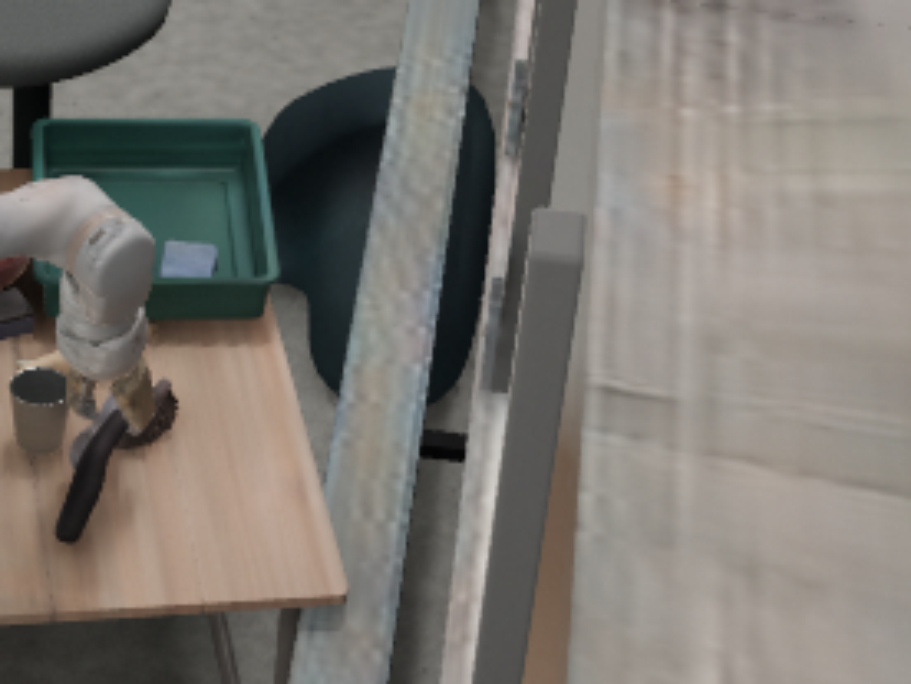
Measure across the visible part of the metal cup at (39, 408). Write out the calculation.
Actual size ≈ 9.5 cm
Endpoints: (39, 366), (39, 456)
Size in pixels = 456 - 366 = 90 px
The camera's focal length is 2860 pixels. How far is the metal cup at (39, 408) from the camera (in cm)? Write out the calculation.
Distance from the camera = focal length * actual size / size in pixels = 2860 * 9.5 / 90 = 301.9 cm
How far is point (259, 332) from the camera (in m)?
3.22
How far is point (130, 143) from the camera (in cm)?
345.3
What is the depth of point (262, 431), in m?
3.07
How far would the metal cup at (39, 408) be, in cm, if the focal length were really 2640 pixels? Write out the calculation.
Distance from the camera = focal length * actual size / size in pixels = 2640 * 9.5 / 90 = 278.7 cm
